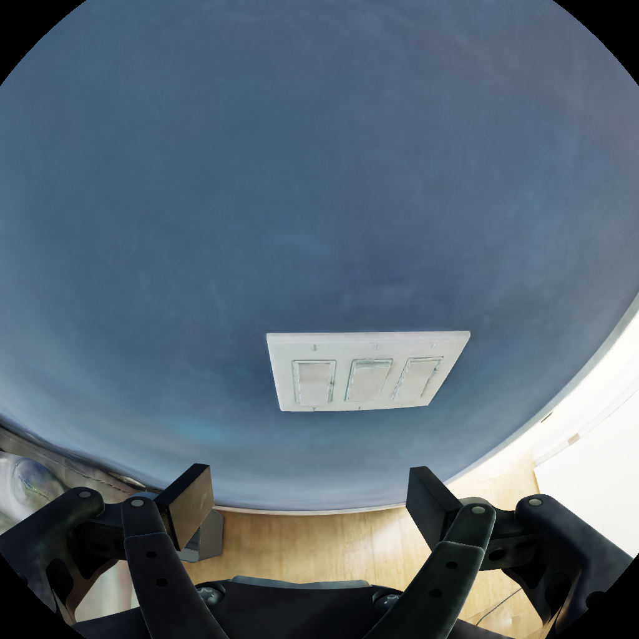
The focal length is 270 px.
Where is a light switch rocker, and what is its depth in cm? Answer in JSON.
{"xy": [316, 390], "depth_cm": 23.5}
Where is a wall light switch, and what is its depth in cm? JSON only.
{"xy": [329, 348], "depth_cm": 19.9}
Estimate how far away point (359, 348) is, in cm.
20.0
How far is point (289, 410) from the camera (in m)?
0.266
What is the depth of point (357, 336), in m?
0.195
